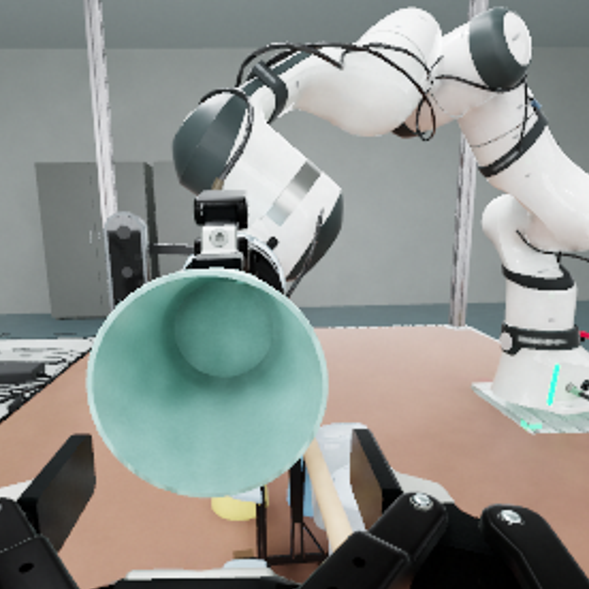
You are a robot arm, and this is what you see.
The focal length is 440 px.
To pick up the mint green cup located at x=184, y=351, how wide is it across, in inches? Somewhere near 2.9 inches.
How long would a straight line from the black wire cup rack located at x=314, y=468 to the mint green cup located at x=184, y=351 be, in inches? Straight line: 6.2 inches.
Nearer to camera: the black wire cup rack located at x=314, y=468, or the black rectangular box located at x=20, y=370? Going with the black wire cup rack.
